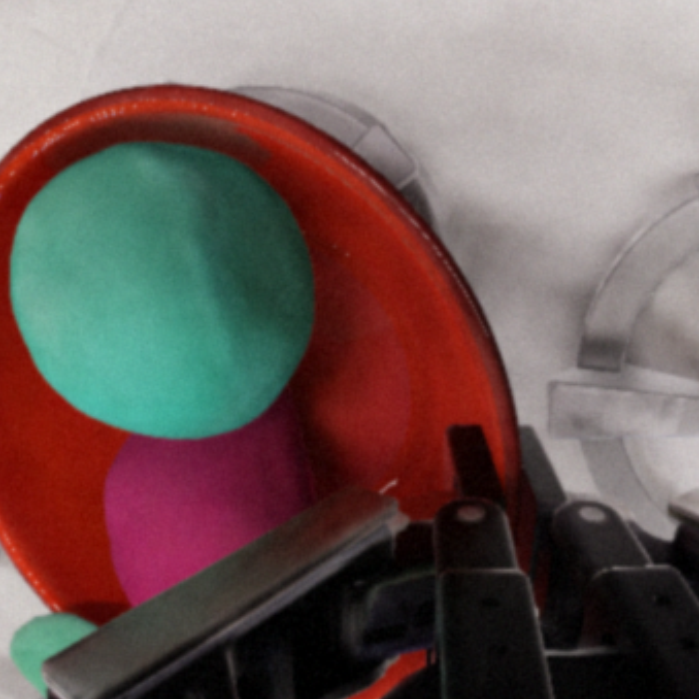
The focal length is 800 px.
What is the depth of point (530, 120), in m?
0.215
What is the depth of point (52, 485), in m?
0.228
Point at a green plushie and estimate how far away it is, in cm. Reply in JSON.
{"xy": [186, 250], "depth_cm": 14.6}
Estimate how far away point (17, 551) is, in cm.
21.7
